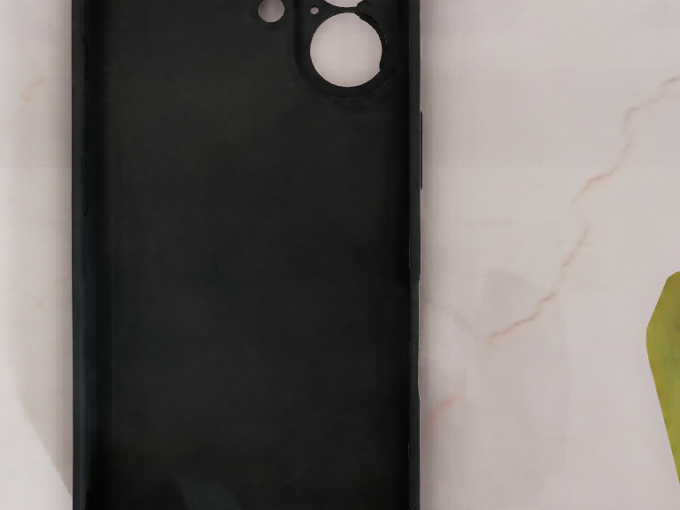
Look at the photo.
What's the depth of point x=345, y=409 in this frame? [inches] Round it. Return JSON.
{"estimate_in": 6}
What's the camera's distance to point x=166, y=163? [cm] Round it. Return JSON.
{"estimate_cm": 17}
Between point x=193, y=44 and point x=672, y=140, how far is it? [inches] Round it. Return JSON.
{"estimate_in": 4}
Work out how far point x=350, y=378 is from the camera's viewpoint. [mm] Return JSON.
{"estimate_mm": 164}
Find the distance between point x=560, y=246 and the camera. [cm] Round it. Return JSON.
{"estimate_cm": 17}
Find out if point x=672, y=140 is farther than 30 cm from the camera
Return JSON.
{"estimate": false}
